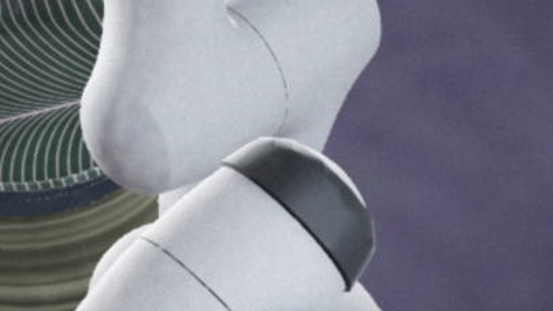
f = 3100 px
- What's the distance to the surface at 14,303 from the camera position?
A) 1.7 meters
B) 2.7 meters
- B)
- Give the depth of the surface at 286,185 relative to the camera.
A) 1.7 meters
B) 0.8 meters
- A)
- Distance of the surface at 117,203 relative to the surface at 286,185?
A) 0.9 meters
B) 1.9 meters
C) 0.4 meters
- A)
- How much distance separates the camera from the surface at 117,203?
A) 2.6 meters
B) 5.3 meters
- A)
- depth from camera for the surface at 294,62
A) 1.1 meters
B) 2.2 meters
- B)
